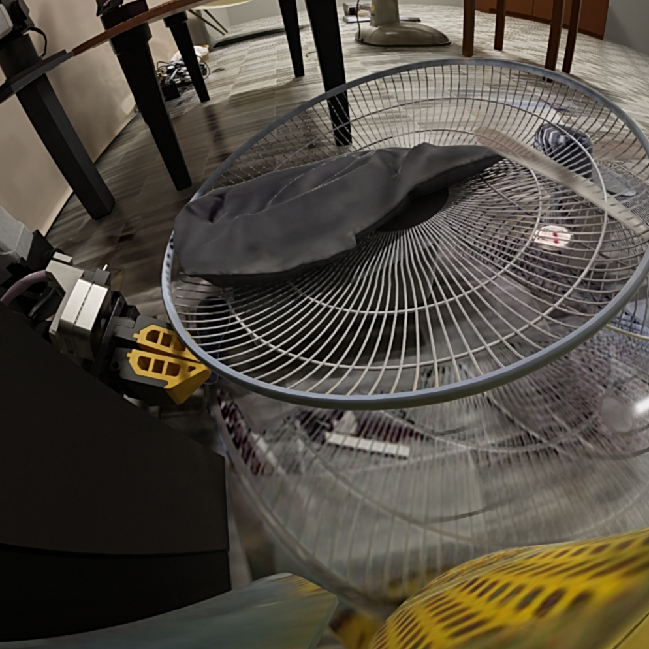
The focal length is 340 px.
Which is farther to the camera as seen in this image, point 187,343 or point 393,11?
point 393,11

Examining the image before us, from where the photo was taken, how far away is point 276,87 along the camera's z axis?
0.773 meters

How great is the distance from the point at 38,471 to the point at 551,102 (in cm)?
108.1

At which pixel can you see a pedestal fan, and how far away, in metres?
(384,27), 0.940 metres

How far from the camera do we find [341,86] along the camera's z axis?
1.284ft

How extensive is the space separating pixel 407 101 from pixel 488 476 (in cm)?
72.5

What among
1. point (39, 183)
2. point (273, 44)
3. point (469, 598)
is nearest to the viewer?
point (469, 598)

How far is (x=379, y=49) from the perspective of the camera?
0.948m

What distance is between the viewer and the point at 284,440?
0.908 ft

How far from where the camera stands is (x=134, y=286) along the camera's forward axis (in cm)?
40.6

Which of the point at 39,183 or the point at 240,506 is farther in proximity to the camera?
the point at 39,183

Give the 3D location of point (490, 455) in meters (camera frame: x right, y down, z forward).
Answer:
(0.137, 0.107, 0.245)

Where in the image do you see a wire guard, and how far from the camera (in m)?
[630,335], 0.186 m

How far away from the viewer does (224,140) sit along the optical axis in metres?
0.611

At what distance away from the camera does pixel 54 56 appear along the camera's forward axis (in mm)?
303

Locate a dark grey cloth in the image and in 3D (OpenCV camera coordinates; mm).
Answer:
(324, 212), at (0, -97, 287)

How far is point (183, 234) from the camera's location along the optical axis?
0.285 metres

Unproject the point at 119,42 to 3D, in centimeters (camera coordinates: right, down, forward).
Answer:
(-28.9, -39.9, 30.5)

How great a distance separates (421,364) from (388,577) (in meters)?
0.169

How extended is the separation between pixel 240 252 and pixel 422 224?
0.510 ft
